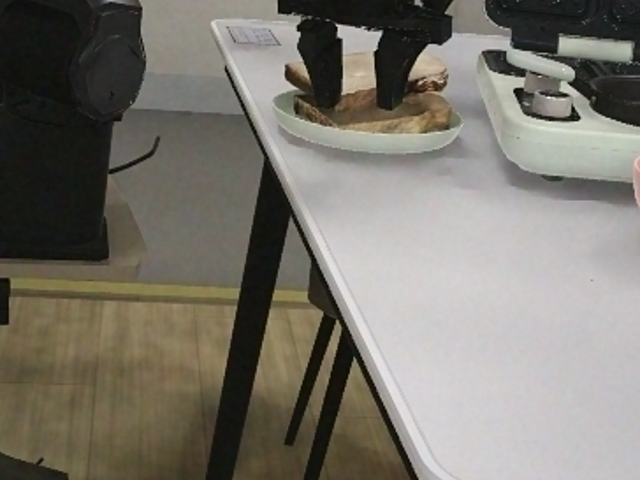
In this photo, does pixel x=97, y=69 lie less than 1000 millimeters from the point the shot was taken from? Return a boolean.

true

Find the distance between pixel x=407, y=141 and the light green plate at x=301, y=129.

I get 96 millimeters.

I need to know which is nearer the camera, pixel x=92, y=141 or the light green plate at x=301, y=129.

Going with pixel x=92, y=141.

